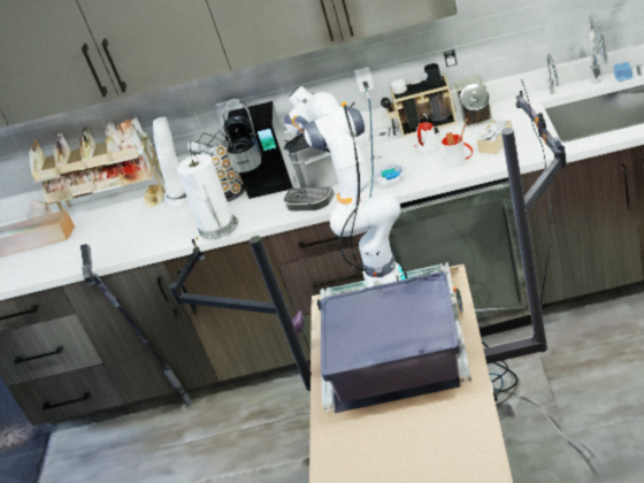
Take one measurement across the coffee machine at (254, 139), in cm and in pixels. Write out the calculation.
Physical size ≈ 40.4 cm
Endpoints: (247, 107), (268, 194)
Apparent size = sqrt((268 - 247)^2 + (194 - 107)^2) = 89 px
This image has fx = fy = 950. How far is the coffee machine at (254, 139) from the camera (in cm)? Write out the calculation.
Depth = focal length * physical size / apparent size = 950 * 40.4 / 89 = 431.2 cm
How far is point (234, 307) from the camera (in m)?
3.22
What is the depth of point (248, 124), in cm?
392.7
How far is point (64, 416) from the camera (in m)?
4.41
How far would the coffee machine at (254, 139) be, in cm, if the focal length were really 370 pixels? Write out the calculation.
Depth = focal length * physical size / apparent size = 370 * 40.4 / 89 = 168.0 cm
